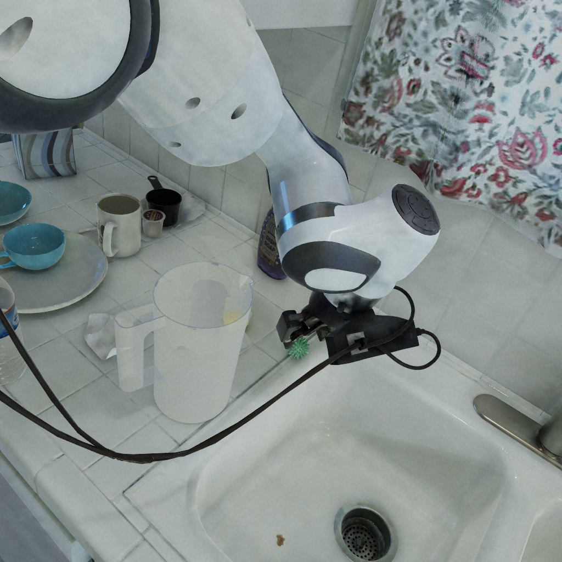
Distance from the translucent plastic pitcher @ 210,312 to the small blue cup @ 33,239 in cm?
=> The distance from the small blue cup @ 33,239 to the translucent plastic pitcher @ 210,312 is 42.7 centimeters.
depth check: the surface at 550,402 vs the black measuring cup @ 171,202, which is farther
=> Depth comparison of the surface at 550,402 and the black measuring cup @ 171,202: the farther is the black measuring cup @ 171,202.
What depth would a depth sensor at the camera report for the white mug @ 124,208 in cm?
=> The white mug @ 124,208 appears at a camera distance of 93.2 centimeters.
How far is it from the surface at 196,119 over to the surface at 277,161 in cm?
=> Between the surface at 196,119 and the surface at 277,161, the distance is 23.0 centimeters.
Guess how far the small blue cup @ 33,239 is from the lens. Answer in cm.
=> Along the camera's viewing axis, the small blue cup @ 33,239 is 91.5 centimeters out.
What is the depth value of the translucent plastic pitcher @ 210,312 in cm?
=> The scene depth at the translucent plastic pitcher @ 210,312 is 72.5 centimeters.
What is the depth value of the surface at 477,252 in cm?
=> The camera sees the surface at 477,252 at a depth of 79.9 centimeters.
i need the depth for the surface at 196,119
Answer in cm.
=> The surface at 196,119 appears at a camera distance of 33.0 centimeters.
